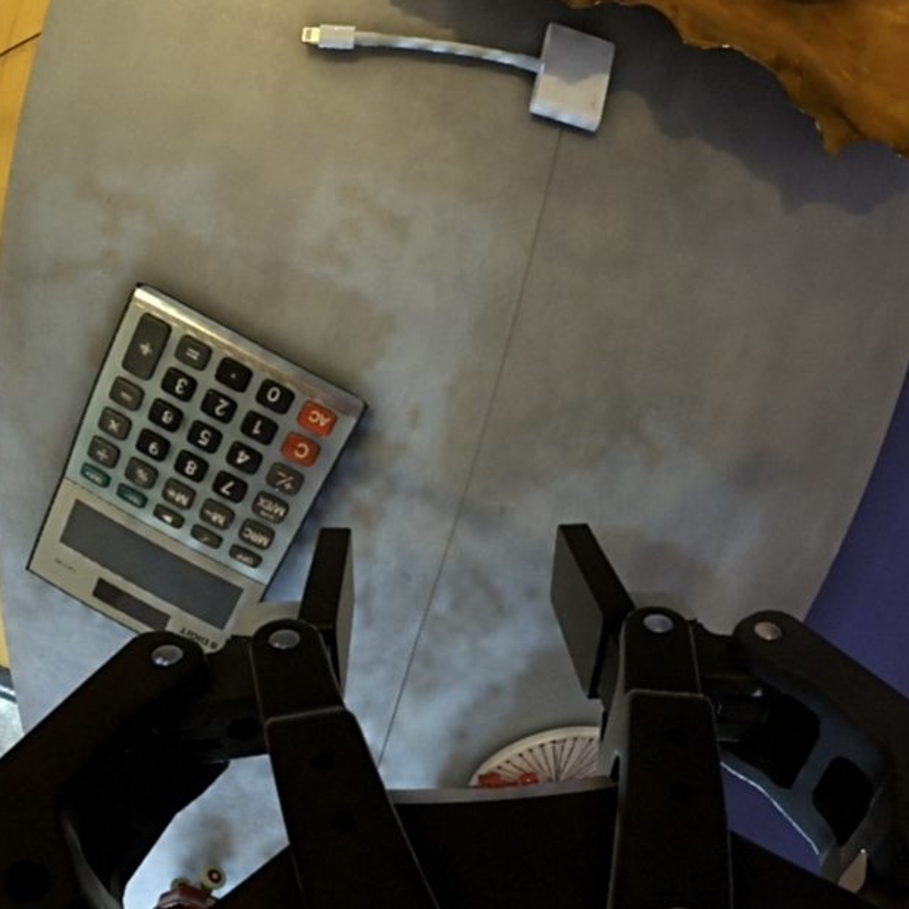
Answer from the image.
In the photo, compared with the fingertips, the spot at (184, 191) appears higher.
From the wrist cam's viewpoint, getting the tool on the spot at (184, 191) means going up.
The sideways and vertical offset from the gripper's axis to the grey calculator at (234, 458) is 3.0 in left and 0.5 in down.
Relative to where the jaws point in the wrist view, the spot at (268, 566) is 2.4 in down.
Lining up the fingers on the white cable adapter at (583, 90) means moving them 2.2 in right and 5.0 in up.
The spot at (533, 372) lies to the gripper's right.
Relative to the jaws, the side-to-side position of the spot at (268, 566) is 2.7 in left.
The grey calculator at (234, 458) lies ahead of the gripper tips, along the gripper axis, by 3.5 in.
